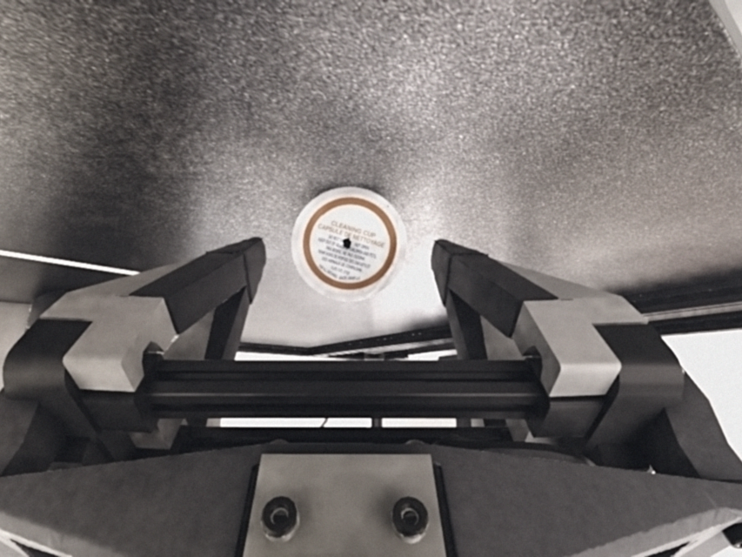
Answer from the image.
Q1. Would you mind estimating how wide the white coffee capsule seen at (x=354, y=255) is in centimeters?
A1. 5.1 cm

